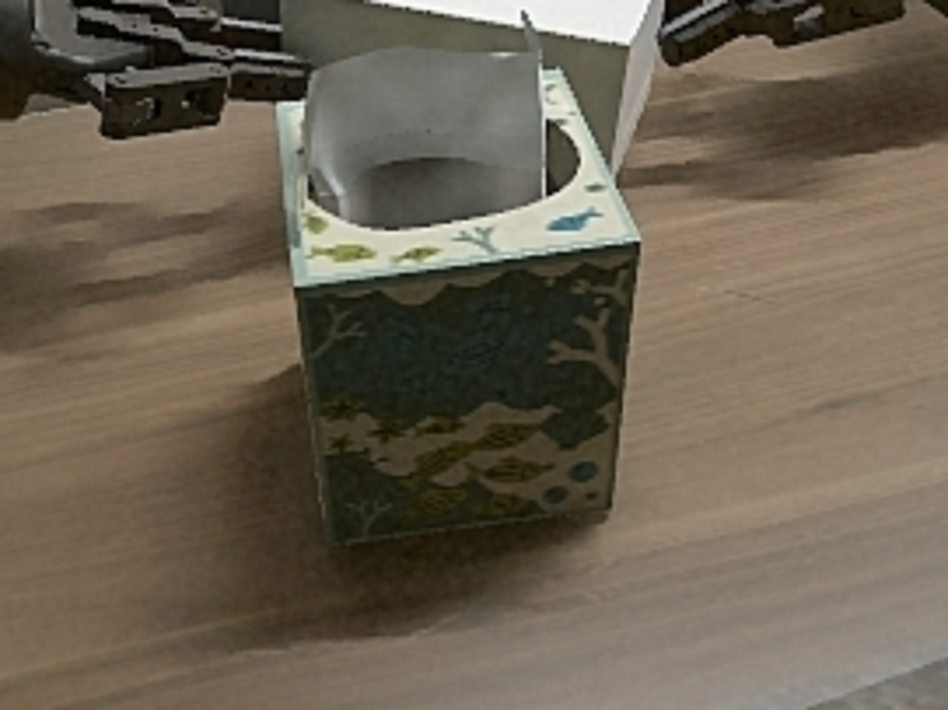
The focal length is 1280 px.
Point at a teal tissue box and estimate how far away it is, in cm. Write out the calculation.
Location: (404, 361)
Edges: (297, 325), (635, 284)
Size in the image = √((635 - 297)² + (325 - 284)²) = 340 px
Real size ≈ 11.1 cm
Distance from the camera = focal length · real size / size in the image = 1280 · 11.1 / 340 = 41.8 cm
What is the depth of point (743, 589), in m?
0.455
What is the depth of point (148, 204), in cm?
66.7
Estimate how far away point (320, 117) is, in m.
0.430
